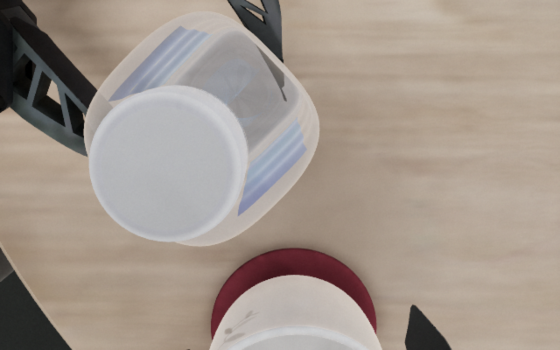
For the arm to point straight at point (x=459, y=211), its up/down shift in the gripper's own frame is 1.4 in down.
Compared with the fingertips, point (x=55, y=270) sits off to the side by 5.2 in to the left.
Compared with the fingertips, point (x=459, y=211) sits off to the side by 3.7 in to the right.
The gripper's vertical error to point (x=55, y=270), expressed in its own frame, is 2.8 in down.
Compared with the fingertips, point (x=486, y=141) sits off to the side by 4.2 in to the right.
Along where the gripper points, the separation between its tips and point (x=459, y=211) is 9.6 in.
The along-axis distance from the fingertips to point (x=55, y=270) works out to 9.5 in.
